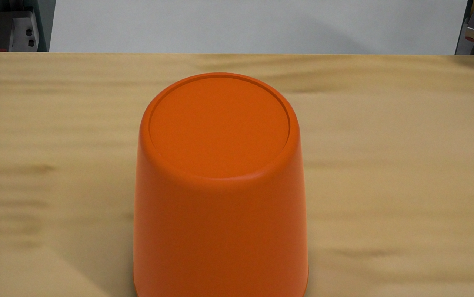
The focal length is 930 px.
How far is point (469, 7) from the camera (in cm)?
53.3
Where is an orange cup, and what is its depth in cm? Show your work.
Location: (187, 210)
Edges: (134, 184), (304, 184)
Apparent span = 304 − 134 = 170 px
Real span ≈ 5.8 cm
Depth = focal length × real span ÷ apparent span = 930 × 5.8 ÷ 170 = 31.7 cm
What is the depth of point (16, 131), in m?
0.43
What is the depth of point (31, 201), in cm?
40.0
